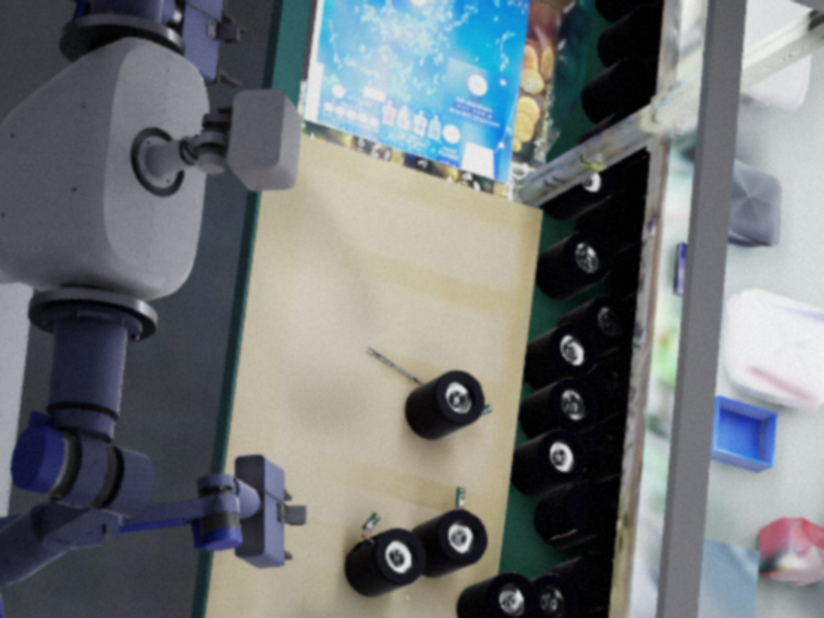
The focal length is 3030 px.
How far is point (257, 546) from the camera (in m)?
4.33
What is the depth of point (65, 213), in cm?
386.1
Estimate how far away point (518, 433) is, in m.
4.85
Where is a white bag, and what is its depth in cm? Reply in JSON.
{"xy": [790, 341], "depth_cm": 454.2}
